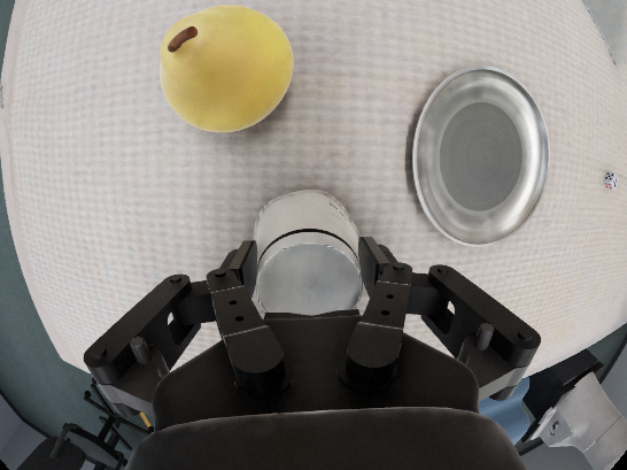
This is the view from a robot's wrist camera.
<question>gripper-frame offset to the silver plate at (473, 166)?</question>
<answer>12.7 centimetres to the right; 4.9 centimetres up; 4.2 centimetres forward</answer>
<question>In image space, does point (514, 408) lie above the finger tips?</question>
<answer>nope</answer>
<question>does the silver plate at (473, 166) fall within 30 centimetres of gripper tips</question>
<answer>yep</answer>
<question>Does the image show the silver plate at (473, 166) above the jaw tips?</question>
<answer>yep</answer>
